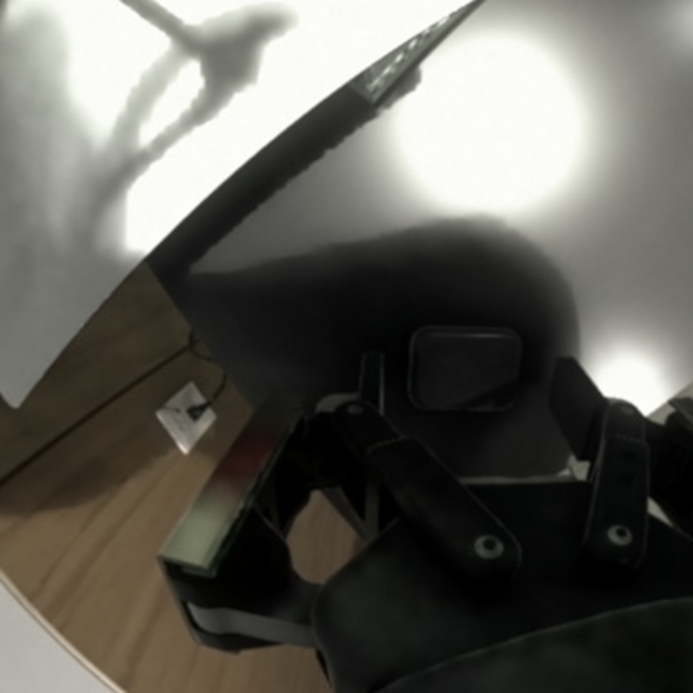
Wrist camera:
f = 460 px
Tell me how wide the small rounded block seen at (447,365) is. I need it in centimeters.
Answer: 4
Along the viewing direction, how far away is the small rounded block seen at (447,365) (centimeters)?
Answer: 17
